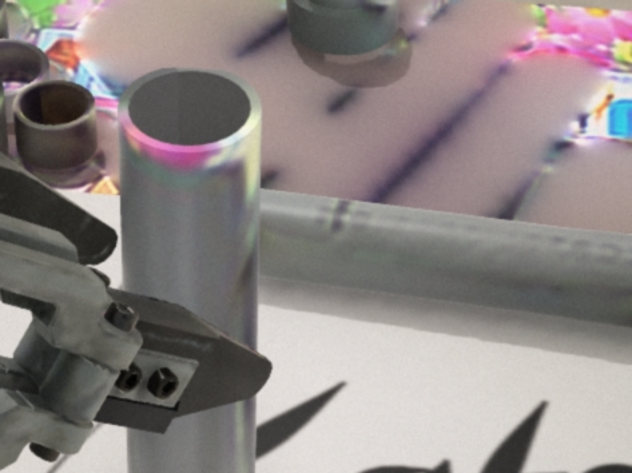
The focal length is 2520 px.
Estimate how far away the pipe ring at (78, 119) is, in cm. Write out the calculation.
Actual size ≈ 2.1 cm
Edge pixels: (14, 127), (95, 122)
Apparent size = √((95 − 14)² + (127 − 122)²) = 81 px
Depth = focal length × actual size ÷ apparent size = 2520 × 2.1 ÷ 81 = 65.3 cm
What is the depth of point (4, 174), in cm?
47.3
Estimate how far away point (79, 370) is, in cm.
40.6
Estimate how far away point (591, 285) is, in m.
0.579
